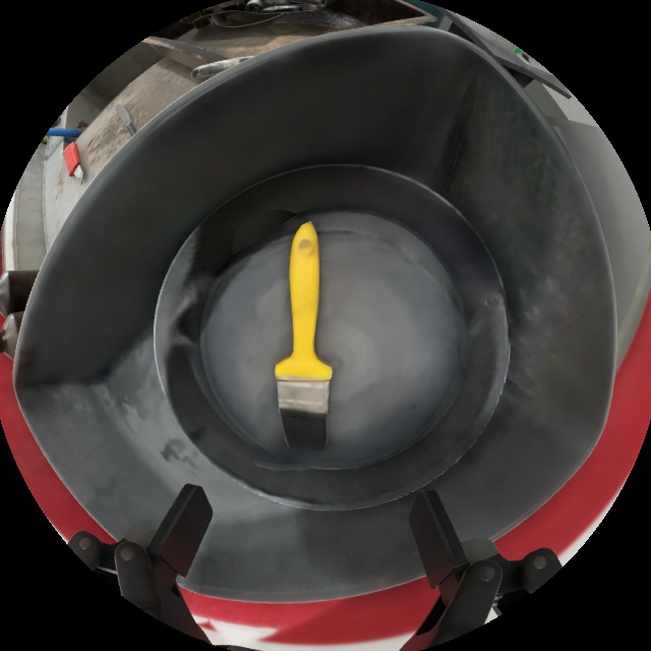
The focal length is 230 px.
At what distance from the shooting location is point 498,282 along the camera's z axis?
0.462 feet

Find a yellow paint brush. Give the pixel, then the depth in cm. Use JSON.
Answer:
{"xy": [293, 374], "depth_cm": 19.3}

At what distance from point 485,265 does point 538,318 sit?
7.1 centimetres

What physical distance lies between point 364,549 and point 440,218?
0.310 meters

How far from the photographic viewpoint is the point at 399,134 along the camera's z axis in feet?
0.447

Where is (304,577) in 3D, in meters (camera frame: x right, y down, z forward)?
(-0.022, 0.270, 0.144)

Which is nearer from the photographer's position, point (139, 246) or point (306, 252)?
point (139, 246)

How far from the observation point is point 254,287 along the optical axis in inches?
7.66

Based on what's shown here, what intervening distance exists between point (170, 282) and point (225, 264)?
5.8cm

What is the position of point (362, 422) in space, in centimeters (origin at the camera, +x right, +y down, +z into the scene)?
(3.7, 9.7, 21.7)

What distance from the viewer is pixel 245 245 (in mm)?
187

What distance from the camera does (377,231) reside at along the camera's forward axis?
18.8 centimetres

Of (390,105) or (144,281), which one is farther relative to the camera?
(144,281)

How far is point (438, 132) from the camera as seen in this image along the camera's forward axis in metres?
0.124

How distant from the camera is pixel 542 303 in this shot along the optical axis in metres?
0.130

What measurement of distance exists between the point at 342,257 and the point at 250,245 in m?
0.080

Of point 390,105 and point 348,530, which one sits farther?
point 348,530

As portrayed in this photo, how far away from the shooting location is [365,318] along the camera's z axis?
0.200 m
